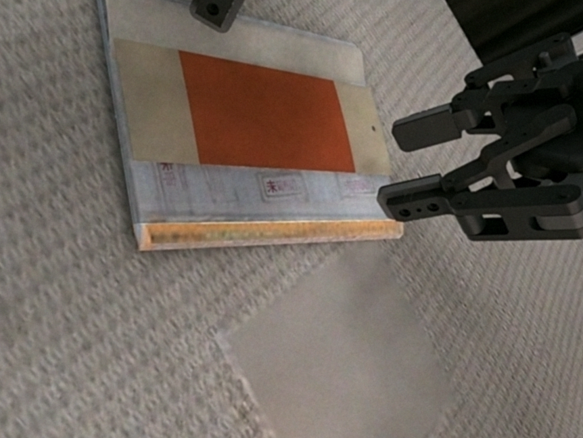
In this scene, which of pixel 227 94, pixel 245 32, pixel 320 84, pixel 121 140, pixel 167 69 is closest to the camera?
pixel 121 140

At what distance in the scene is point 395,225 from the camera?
429mm

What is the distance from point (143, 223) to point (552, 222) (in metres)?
0.189

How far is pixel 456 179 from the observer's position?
325 millimetres

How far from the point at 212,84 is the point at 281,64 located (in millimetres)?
66

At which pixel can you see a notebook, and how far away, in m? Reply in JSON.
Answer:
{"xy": [208, 218], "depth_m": 0.321}

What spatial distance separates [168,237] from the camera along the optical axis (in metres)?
0.300

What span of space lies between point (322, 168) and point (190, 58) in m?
0.108

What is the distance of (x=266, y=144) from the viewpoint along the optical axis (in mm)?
364

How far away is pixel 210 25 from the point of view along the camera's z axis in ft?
0.994

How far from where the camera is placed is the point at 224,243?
326 mm

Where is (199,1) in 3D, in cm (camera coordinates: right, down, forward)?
(-4.3, -10.1, 28.7)

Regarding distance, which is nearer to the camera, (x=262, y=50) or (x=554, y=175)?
(x=554, y=175)

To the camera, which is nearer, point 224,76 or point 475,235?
point 475,235

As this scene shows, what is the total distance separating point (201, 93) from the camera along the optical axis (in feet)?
1.117

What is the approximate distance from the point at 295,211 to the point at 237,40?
0.356 feet

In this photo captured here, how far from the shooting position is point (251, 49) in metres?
0.380

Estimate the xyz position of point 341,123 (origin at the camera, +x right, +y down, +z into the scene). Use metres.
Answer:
(0.033, -0.064, 0.418)

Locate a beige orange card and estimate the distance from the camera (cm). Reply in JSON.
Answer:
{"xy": [247, 118], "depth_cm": 35.9}
